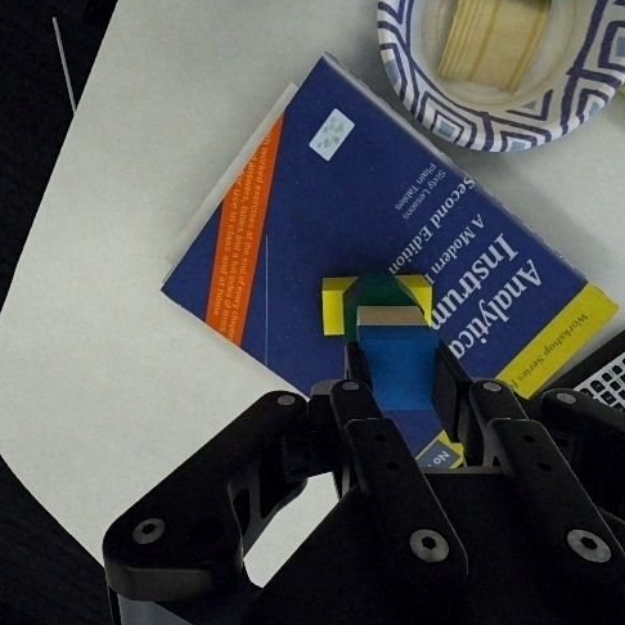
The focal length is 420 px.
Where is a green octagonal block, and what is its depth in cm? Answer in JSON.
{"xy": [369, 284], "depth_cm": 21.1}
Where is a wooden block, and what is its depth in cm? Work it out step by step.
Location: (511, 37)
Edges: (450, 20), (538, 43)
Size in the image = √((538 − 450)² + (43 − 20)²) = 91 px
Actual size ≈ 5.6 cm
Depth = focal length × actual size ÷ size in the image = 420 × 5.6 ÷ 91 = 25.8 cm
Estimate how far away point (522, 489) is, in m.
0.079
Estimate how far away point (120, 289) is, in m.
0.335
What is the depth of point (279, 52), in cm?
27.8
